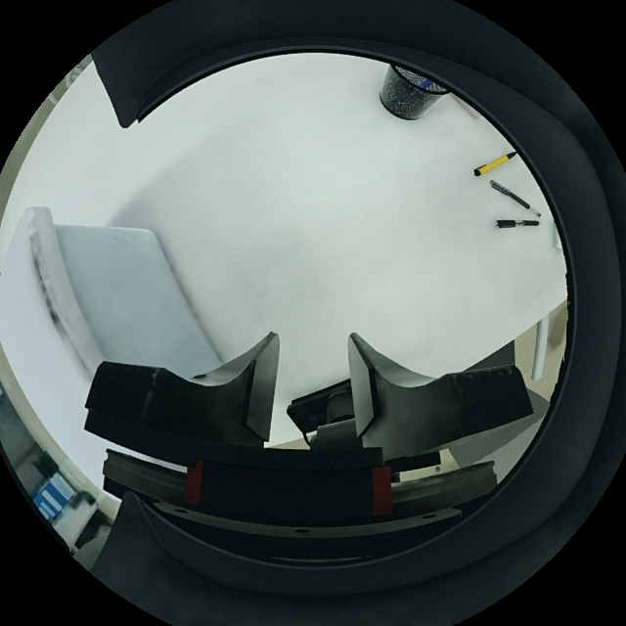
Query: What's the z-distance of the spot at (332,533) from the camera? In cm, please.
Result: about 2.3 cm
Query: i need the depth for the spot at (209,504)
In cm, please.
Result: about 2.5 cm
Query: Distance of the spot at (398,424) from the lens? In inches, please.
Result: about 2.4 in
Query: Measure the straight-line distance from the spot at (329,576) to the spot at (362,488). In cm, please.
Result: about 2.1 cm
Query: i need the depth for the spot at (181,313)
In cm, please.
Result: about 32.5 cm
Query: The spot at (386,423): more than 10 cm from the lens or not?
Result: no
